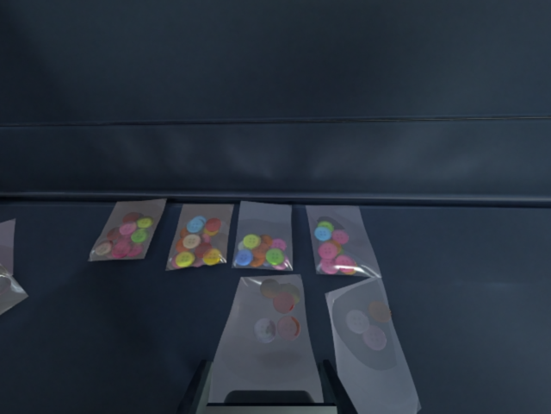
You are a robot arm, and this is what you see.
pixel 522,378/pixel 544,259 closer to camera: pixel 522,378
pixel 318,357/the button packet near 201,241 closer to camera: pixel 318,357
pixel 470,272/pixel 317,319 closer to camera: pixel 317,319
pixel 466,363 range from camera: 154 mm
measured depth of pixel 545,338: 164 mm
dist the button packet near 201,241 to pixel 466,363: 198 mm
